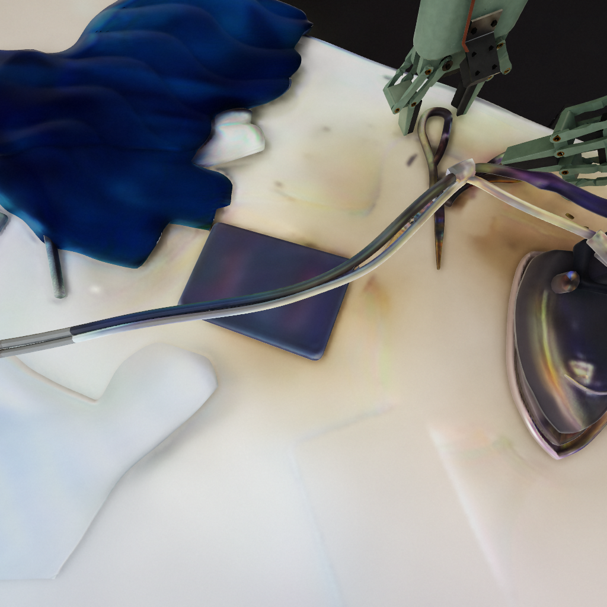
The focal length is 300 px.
| the dark grey rod at (x=51, y=254) distance from lens | 43.3 centimetres. |
| the small white crumpled cloth at (x=239, y=143) camera depth | 41.9 centimetres. |
| distance from camera to the long thin cable at (x=154, y=318) | 23.2 centimetres. |
| estimated depth of the black steam iron at (x=570, y=381) | 27.3 centimetres. |
| the surface at (x=387, y=234) depth estimate | 22.2 centimetres. |
| the scissors at (x=441, y=149) observed depth | 38.3 centimetres. |
